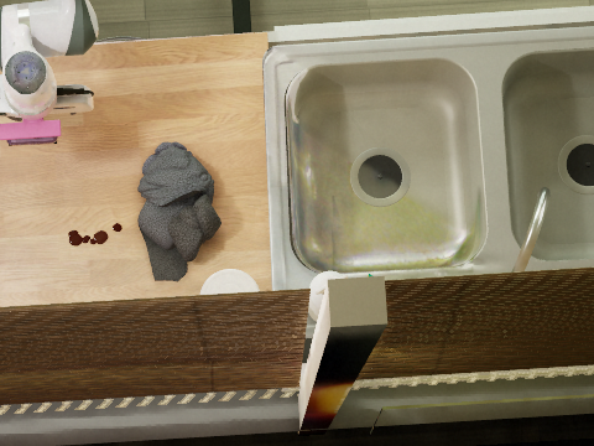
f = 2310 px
viewer distance to the dark grey cloth near (180, 239): 4.1 m
the sink drain near (380, 175) depth: 4.4 m
the spot at pixel (545, 376) depth value: 4.3 m
camera-to-spot at pixel (139, 315) distance: 3.0 m
camera depth of the spot at pixel (245, 154): 4.2 m
line length the spot at pixel (139, 315) to the sink drain near (380, 175): 1.4 m
